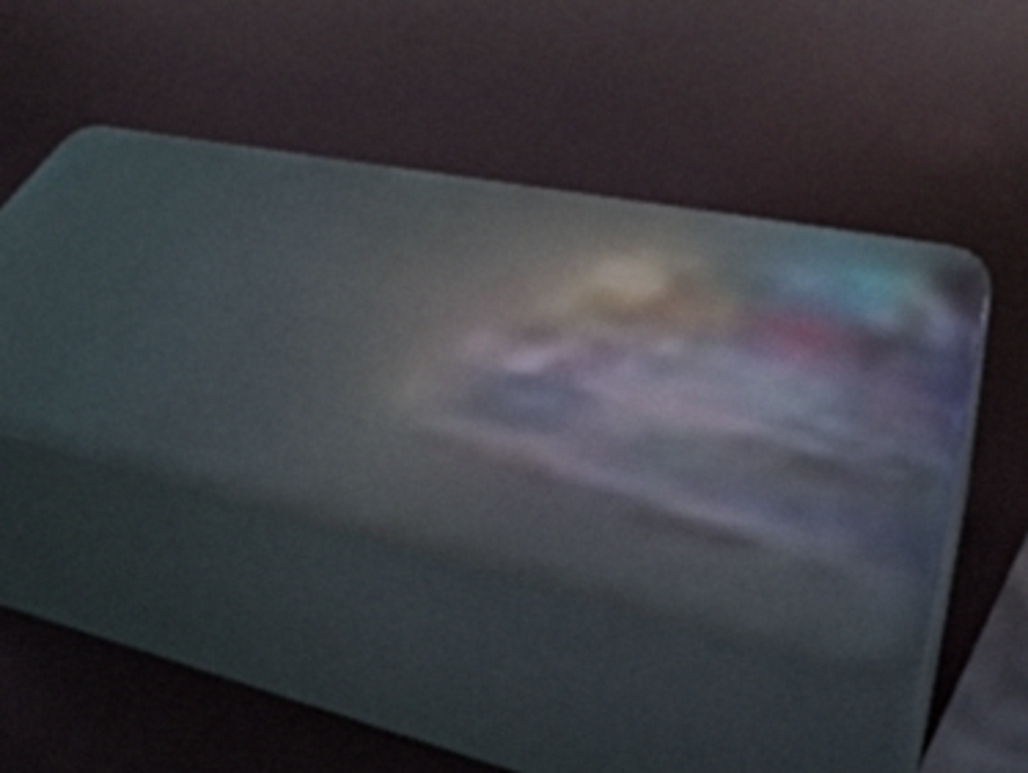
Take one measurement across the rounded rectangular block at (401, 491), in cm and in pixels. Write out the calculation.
True size ~ 9.7 cm
Edge pixels: (361, 720), (457, 176)
Size in the image = sqrt((457 - 361)**2 + (720 - 176)**2) = 552 px
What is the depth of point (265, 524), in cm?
29.7
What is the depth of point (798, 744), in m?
0.278
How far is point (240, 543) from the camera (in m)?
0.304
